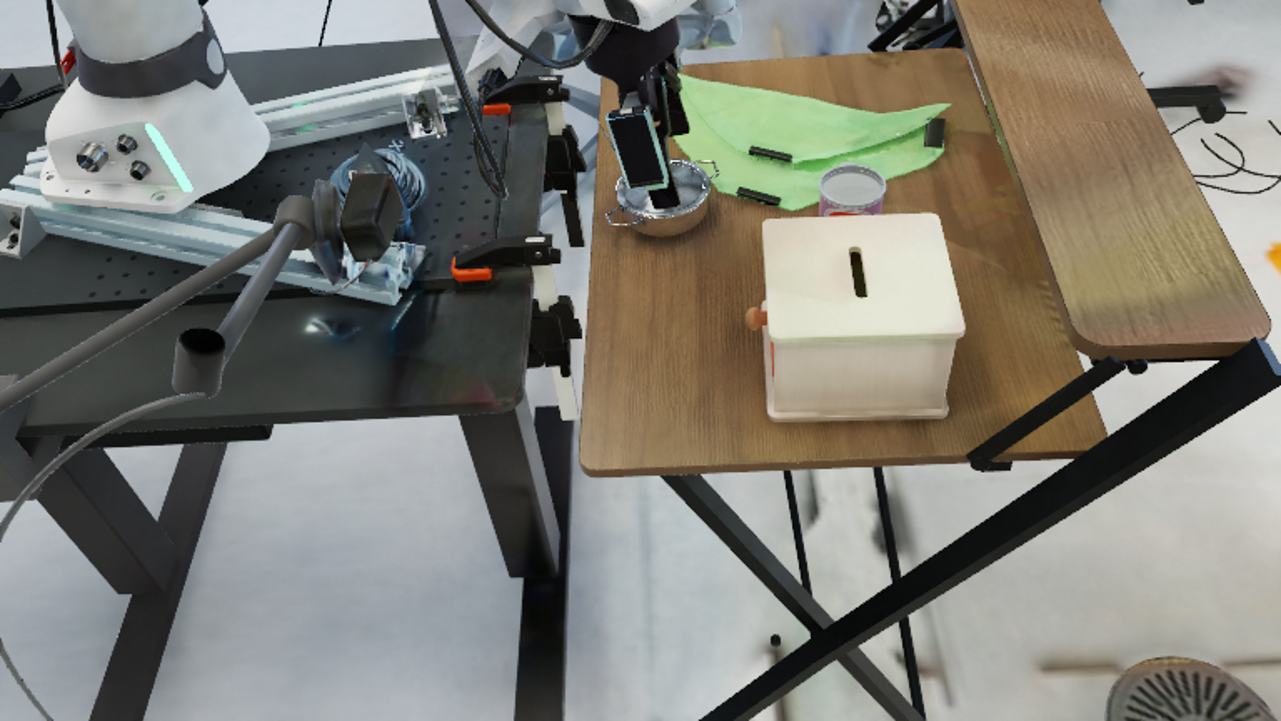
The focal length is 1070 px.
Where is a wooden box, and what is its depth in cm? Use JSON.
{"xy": [823, 326], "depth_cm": 85.9}
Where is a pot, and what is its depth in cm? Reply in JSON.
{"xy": [658, 227], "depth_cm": 110.0}
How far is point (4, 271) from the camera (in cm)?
107.2
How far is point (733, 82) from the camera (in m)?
1.30
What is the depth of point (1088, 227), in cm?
88.2
